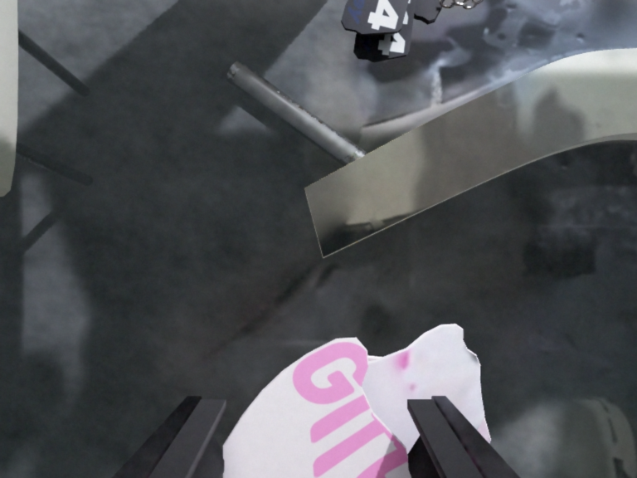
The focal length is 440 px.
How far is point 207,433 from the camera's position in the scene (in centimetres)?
11.0

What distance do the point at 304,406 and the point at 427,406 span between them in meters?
0.036

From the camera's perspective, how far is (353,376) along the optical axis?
13.3cm

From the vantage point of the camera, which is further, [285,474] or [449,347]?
[449,347]

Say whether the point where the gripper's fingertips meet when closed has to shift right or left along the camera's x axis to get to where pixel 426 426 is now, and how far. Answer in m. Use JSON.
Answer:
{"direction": "right", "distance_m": 0.029}

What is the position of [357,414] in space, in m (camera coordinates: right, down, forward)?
(0.012, 0.052, 0.131)

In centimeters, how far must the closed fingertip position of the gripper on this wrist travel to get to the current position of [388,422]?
4.2

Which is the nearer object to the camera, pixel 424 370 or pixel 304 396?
pixel 304 396

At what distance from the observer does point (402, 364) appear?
0.552ft

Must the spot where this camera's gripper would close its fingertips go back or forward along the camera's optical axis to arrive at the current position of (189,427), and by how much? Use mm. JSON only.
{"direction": "back", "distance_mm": 23}

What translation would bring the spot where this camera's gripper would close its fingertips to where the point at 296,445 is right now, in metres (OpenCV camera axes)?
(-0.006, 0.003, -0.006)

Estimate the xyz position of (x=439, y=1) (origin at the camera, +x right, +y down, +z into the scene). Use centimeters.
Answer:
(5.1, -10.0, 18.4)

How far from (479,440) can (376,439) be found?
35 millimetres

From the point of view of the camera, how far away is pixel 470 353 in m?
0.169

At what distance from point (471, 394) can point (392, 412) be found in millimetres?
31

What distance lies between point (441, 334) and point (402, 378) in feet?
0.075

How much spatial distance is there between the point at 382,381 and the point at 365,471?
0.042 metres

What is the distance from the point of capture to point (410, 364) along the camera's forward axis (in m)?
0.168

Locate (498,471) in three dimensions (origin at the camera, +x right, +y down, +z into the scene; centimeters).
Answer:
(3.8, 4.8, 9.2)

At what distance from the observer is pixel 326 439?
13.1cm

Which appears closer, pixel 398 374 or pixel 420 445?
pixel 420 445

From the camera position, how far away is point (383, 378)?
0.168m

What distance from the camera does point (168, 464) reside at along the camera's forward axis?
0.315 feet

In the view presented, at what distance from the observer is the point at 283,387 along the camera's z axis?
0.132 metres
